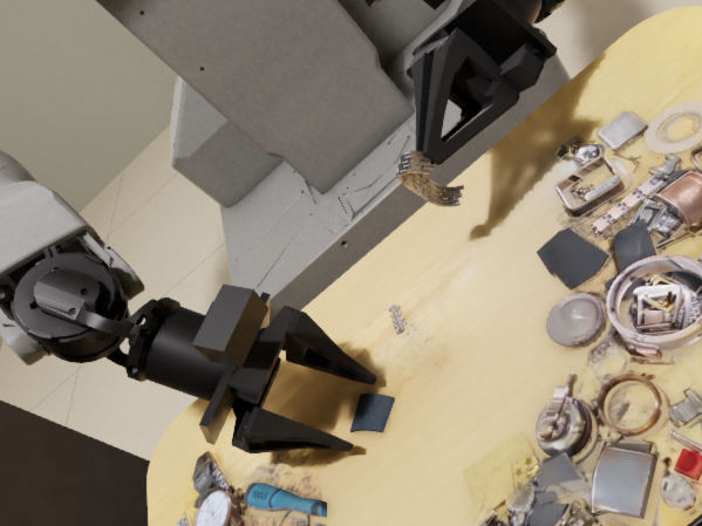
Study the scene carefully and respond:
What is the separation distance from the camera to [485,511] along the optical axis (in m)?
0.351

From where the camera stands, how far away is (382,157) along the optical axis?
29.67 inches

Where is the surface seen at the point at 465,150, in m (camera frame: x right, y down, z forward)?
(0.135, -0.130, 0.693)

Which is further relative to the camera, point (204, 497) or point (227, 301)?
point (204, 497)

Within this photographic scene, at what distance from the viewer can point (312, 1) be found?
0.676 metres

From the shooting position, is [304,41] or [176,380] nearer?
[176,380]

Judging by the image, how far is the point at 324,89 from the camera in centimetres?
73.0

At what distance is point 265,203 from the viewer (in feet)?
2.960

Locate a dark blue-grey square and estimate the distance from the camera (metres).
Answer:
[380, 408], 0.457 metres

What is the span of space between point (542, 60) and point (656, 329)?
0.657 ft

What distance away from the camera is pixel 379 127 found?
2.529ft

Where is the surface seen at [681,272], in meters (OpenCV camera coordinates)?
(0.204, 0.006, 0.352)

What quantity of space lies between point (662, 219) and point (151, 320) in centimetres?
34.9

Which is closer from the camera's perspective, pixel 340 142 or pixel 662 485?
pixel 662 485

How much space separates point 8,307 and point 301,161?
1.254ft

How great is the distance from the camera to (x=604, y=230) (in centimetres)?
40.9

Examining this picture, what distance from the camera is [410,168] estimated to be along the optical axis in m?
0.419

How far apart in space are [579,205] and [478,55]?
0.130m
